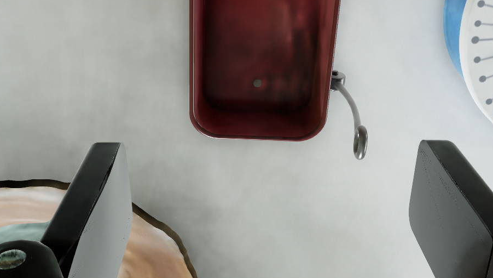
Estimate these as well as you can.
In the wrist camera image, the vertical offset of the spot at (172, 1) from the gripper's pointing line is 0.5 in up.
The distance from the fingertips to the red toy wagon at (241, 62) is 3.4 in.
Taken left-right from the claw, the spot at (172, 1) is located 1.3 in left.
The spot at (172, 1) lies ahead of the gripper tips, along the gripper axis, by 4.4 in.
